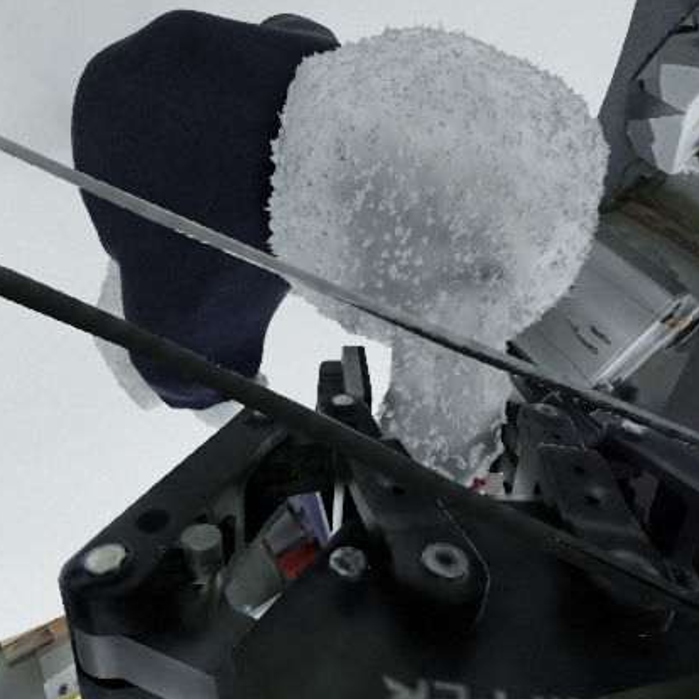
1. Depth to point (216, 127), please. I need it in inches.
6.4
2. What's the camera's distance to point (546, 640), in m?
0.071
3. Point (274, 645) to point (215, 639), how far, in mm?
12
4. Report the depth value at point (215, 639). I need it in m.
0.074
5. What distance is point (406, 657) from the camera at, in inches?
2.6
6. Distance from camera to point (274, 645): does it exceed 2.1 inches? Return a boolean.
true
